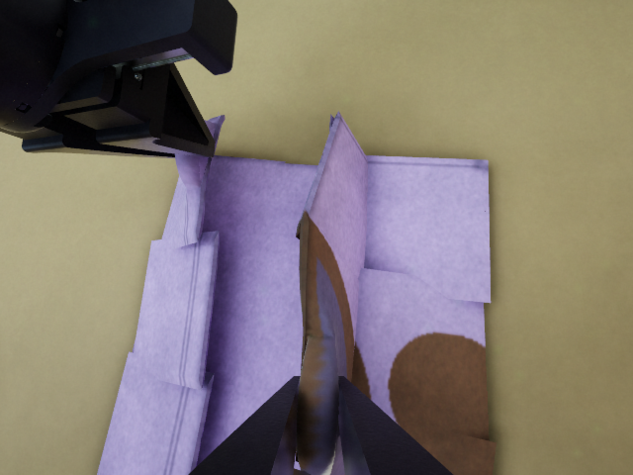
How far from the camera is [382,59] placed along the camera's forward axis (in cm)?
27.4

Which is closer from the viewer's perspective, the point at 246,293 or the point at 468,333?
the point at 468,333

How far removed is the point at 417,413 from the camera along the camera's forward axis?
182mm

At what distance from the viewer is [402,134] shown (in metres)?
0.252

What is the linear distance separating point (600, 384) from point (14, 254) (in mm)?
419

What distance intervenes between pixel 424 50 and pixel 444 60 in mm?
18

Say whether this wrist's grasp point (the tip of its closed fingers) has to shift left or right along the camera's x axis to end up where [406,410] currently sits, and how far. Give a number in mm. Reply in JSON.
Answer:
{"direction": "right", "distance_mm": 46}

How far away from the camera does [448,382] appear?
0.189 meters

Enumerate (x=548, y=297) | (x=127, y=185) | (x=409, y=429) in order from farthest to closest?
1. (x=127, y=185)
2. (x=548, y=297)
3. (x=409, y=429)

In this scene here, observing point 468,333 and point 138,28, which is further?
point 468,333

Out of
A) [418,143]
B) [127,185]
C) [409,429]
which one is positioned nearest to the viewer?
[409,429]

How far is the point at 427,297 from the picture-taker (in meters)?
0.202

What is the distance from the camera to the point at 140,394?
0.725 ft

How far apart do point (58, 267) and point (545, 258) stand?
13.71 inches

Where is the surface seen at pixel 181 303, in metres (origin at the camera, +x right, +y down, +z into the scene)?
(-0.085, 0.041, 0.219)

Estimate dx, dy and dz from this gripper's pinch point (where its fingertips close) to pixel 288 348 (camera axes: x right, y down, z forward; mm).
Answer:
(-19, 17, 96)

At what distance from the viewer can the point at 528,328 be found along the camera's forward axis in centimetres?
20.3

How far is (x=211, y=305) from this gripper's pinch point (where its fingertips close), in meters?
0.103

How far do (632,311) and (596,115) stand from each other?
127 mm

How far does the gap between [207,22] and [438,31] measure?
235 millimetres

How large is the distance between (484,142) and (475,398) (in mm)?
162

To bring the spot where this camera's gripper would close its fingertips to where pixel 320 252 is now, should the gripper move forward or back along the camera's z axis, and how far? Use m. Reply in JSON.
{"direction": "forward", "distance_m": 0.034}

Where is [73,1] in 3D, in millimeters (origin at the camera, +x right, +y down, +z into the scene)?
(-82, -79, 117)

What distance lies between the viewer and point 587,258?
0.207m

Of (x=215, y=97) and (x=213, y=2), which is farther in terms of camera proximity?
(x=215, y=97)

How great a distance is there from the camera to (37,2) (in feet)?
0.356

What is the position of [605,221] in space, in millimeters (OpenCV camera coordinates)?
(175, -10, 211)
